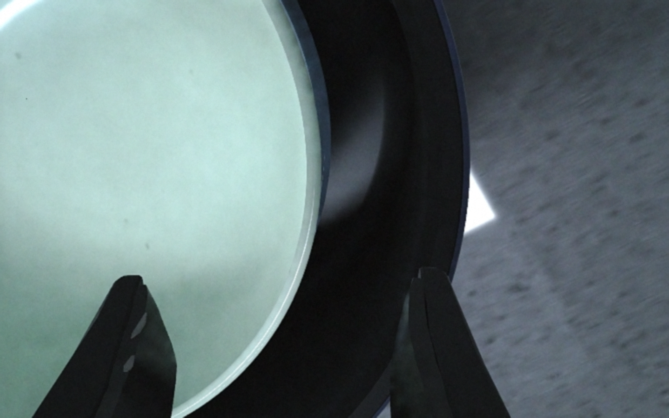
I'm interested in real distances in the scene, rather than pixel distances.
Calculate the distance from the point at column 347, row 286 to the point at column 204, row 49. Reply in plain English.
distance from the point at column 347, row 286 to the point at column 204, row 49 is roughly 7.8 centimetres

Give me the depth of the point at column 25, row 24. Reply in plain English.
The photo places the point at column 25, row 24 at a depth of 19.4 centimetres.

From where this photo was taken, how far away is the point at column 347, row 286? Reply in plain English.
The camera depth at the point at column 347, row 286 is 21.9 centimetres.

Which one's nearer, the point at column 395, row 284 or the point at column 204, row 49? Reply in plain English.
In the comparison between the point at column 395, row 284 and the point at column 204, row 49, the closer to the camera is the point at column 395, row 284.

